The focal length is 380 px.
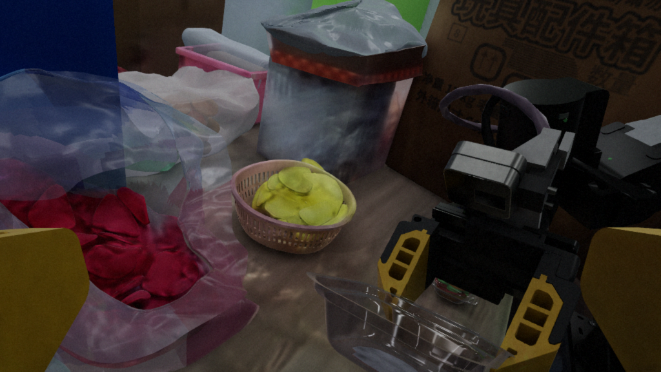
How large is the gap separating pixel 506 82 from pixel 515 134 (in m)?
0.54

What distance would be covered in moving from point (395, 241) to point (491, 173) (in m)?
0.09

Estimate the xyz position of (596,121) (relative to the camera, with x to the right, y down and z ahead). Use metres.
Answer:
(0.205, -0.050, 0.292)

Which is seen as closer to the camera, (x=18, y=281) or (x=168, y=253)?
(x=18, y=281)

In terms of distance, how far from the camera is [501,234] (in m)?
0.26

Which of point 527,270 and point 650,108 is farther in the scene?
point 650,108

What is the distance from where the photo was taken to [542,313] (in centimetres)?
21.8

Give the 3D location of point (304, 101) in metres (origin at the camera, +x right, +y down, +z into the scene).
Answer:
(-0.053, -0.170, 0.763)

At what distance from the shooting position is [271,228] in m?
0.56

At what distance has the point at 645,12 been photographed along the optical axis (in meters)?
0.60

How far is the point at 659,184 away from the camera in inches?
12.46

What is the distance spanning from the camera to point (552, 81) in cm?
30.3

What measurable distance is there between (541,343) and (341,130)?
22.25 inches

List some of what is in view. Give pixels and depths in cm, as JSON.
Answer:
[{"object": "open clear box", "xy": [407, 343], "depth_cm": 12.7}, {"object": "yellow foam slices", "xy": [294, 175], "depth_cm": 68.8}, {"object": "pink plastic basket", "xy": [237, 178], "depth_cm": 62.9}, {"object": "plastic bag", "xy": [374, 33], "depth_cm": 74.9}]

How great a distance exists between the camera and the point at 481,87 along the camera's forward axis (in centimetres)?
28.4

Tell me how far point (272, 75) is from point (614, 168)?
25.01 inches

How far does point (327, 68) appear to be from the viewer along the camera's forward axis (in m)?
0.67

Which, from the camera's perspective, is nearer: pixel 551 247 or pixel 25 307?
pixel 25 307
